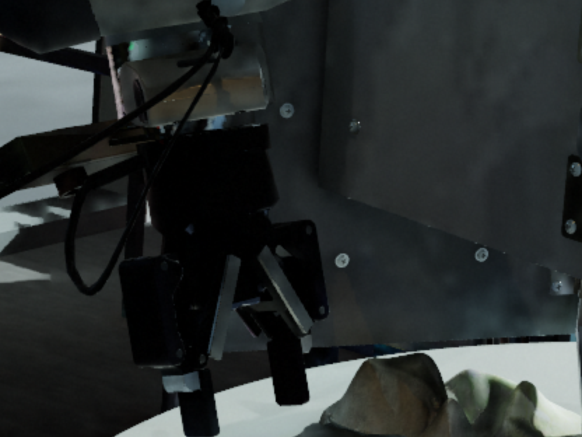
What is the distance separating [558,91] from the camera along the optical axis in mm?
1105

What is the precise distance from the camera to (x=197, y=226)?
1.14 meters

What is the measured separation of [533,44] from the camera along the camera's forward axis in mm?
1116

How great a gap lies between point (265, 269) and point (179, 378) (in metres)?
0.08

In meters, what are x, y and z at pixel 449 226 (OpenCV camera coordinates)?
(0.091, 0.004, 1.187)

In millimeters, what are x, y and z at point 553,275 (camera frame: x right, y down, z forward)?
(174, 38, 1367)

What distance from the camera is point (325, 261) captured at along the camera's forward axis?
130.7 cm

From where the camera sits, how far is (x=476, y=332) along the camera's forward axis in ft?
4.46

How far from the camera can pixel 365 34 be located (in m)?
1.23

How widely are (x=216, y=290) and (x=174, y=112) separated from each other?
0.11 m

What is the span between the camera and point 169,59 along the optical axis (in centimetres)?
111.7

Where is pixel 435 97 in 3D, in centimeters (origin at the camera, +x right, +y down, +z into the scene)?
(8.3, -6.9, 118.5)

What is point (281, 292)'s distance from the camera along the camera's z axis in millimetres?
1176

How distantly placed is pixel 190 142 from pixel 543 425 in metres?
0.36

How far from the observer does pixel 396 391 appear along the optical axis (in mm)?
1330
